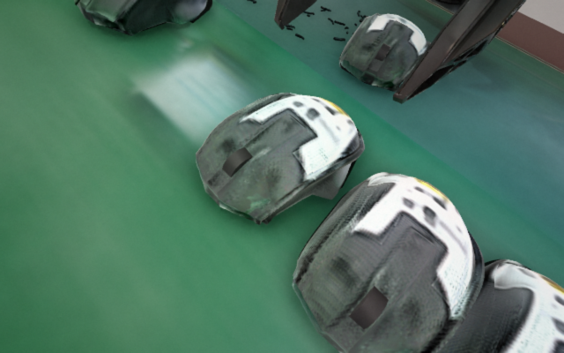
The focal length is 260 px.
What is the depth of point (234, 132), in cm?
14.0
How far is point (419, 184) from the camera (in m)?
0.141
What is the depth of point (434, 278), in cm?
10.7
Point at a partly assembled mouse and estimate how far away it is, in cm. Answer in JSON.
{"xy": [283, 169], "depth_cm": 12.8}
